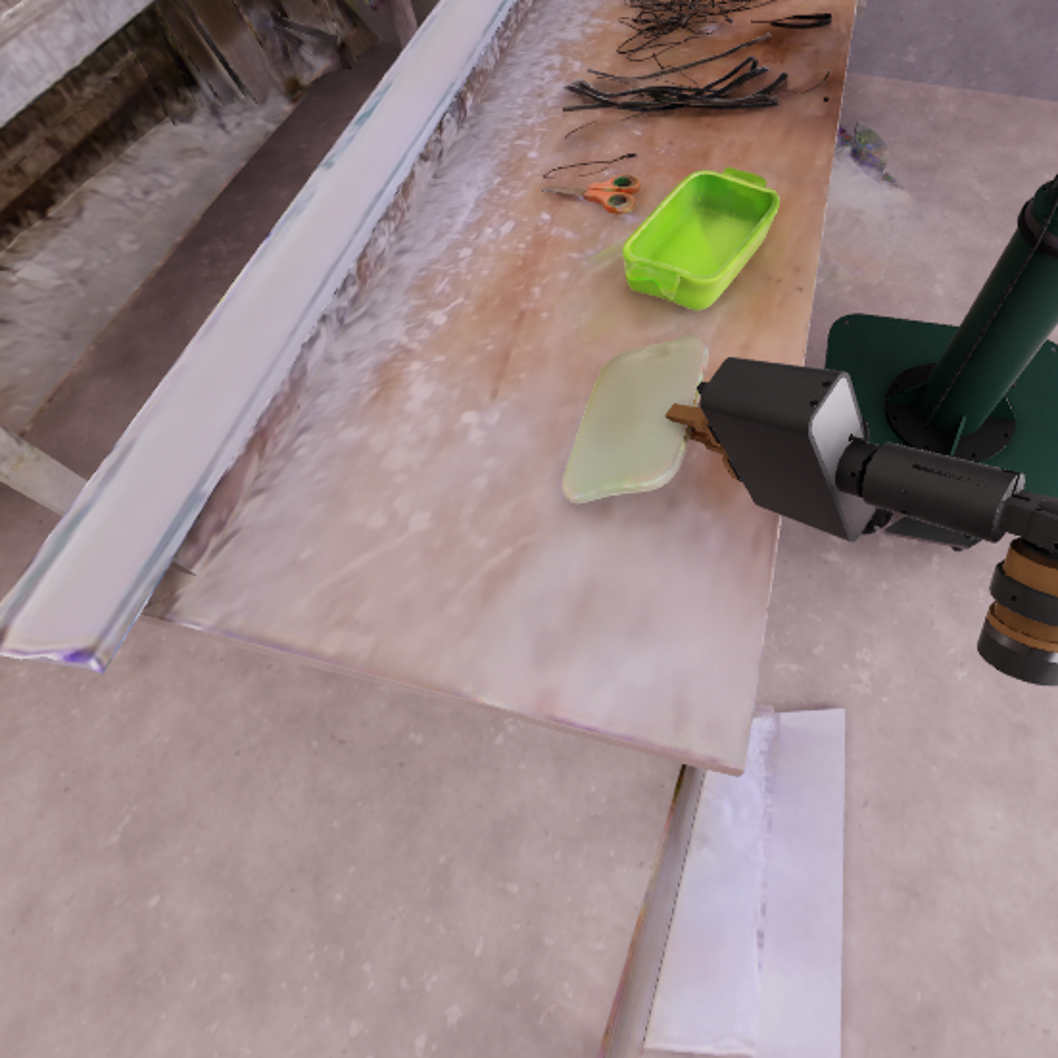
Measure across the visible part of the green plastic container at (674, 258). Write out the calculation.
Physical size ~ 11.8 cm
Opposite edges: (660, 201), (741, 270)
Apparent size = sqrt((741 - 660)**2 + (270 - 201)**2) = 106 px
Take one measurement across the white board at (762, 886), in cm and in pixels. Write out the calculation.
Physical size ~ 28.8 cm
Opposite edges: (678, 885), (842, 888)
Apparent size = sqrt((842 - 678)**2 + (888 - 885)**2) = 164 px
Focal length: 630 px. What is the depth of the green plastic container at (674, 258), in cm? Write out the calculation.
Distance from the camera = focal length * physical size / apparent size = 630 * 11.8 / 106 = 70.1 cm
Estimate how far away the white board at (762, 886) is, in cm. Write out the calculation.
Distance from the camera = focal length * physical size / apparent size = 630 * 28.8 / 164 = 110.6 cm
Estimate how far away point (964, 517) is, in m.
0.357
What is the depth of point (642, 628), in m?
0.505
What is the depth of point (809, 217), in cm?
72.4
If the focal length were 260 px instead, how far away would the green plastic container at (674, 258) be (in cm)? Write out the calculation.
Distance from the camera = focal length * physical size / apparent size = 260 * 11.8 / 106 = 28.9 cm
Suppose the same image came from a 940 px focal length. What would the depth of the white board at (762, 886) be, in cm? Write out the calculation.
Distance from the camera = focal length * physical size / apparent size = 940 * 28.8 / 164 = 165.1 cm
